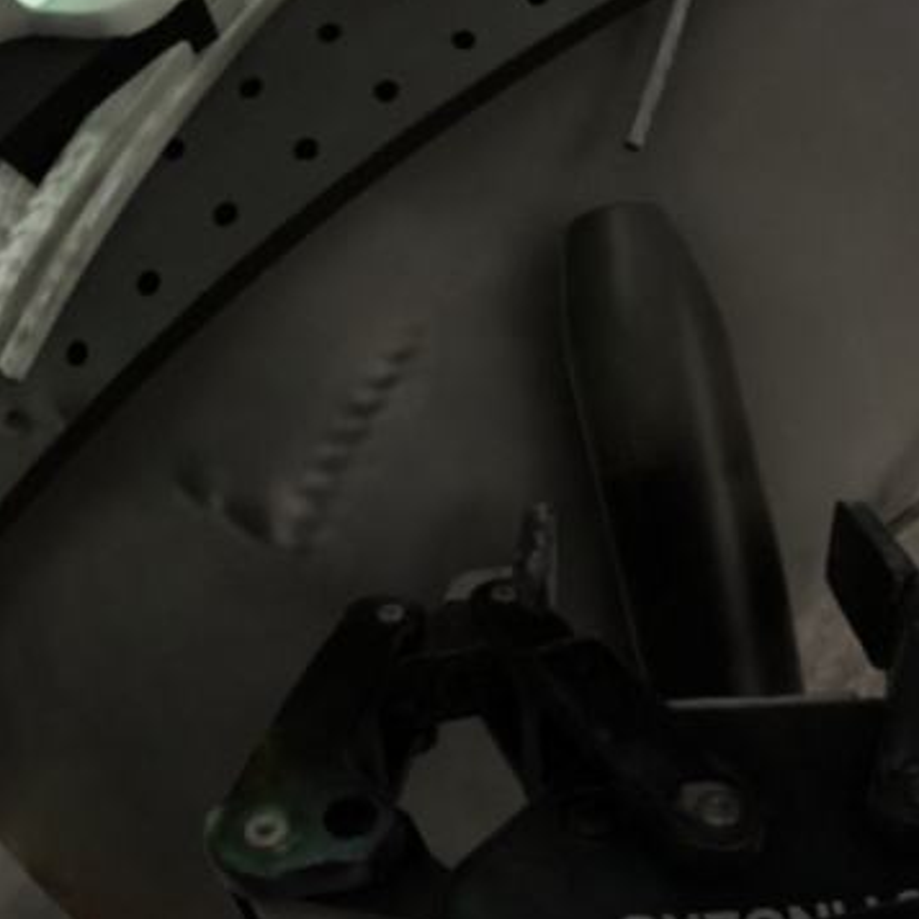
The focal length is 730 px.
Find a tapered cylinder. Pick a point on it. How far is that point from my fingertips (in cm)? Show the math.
Where the fingertips would meet: pixel (690, 530), depth ≈ 17.2 cm
Tapered cylinder: pixel (657, 413), depth ≈ 15.1 cm
Ahead = object depth - fingertip depth = 15.1 - 17.2 = -2.1 cm
Right of the fingertips ≈ -1.1 cm
Down from the fingertips ≈ -2.6 cm
Distance = √(ahead² + right² + down²) = √((-2.1)² + (-1.1)² + (-2.6)²) = 3.5 cm
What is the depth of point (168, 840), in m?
0.169
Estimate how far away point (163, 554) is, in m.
0.171
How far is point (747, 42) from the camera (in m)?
0.196
